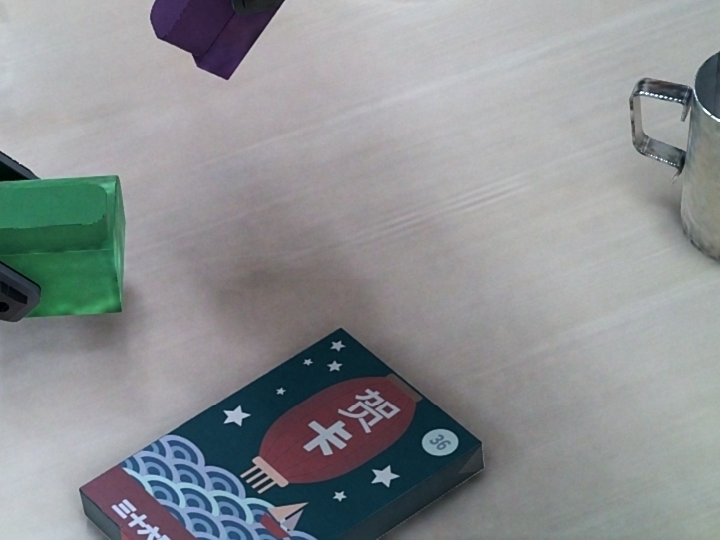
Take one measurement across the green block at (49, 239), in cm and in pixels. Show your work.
Actual size ≈ 6.3 cm
Edge pixels: (46, 179), (54, 315)
Apparent size = √((54 − 46)² + (315 − 179)²) = 136 px
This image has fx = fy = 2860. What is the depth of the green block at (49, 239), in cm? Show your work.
Distance from the camera = focal length × actual size / apparent size = 2860 × 6.3 / 136 = 132.5 cm
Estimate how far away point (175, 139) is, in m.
1.416
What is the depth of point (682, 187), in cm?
135.9
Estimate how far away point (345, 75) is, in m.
1.442
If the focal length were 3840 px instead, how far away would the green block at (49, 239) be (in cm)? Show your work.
Distance from the camera = focal length × actual size / apparent size = 3840 × 6.3 / 136 = 177.9 cm
